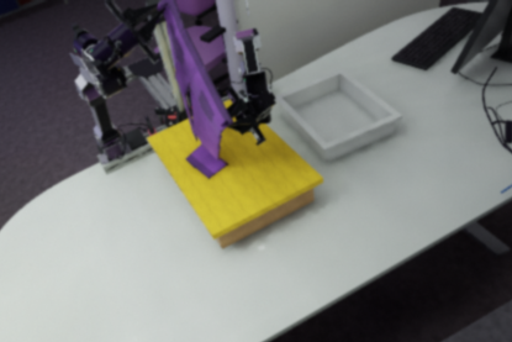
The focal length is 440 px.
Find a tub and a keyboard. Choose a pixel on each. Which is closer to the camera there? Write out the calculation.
Tub: at (341, 131), depth: about 150.1 cm
Keyboard: at (450, 24), depth: about 177.3 cm
Depths: 150.1 < 177.3
Closer: tub
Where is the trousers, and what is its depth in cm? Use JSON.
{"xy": [205, 116], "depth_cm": 115.4}
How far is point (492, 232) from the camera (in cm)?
198.4
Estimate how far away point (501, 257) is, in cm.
189.9
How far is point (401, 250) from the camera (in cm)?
116.3
